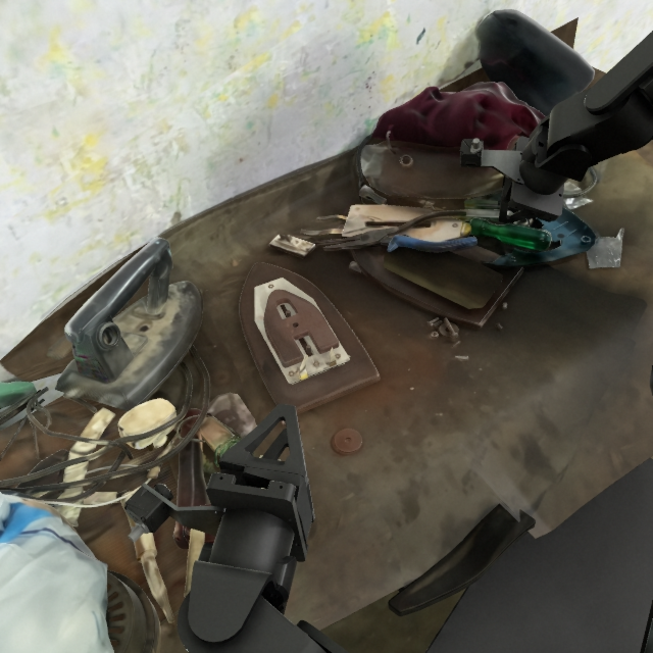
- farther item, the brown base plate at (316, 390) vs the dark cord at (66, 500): the brown base plate
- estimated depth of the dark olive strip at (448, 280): 964 mm
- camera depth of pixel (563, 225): 1039 mm
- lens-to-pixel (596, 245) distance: 1006 mm
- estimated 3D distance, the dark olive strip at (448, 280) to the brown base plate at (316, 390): 226 mm
